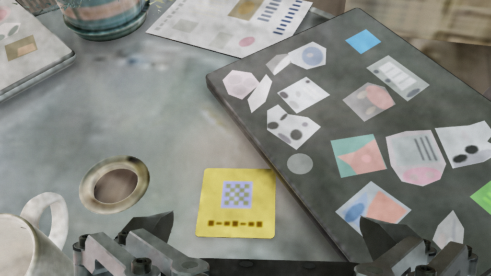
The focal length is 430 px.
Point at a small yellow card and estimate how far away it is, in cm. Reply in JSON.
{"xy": [233, 199], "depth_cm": 44.1}
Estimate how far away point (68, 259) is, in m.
0.38
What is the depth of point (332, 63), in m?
0.52
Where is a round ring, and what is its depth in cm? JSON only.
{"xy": [120, 161], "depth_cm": 48.2}
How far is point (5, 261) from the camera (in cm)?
38.9
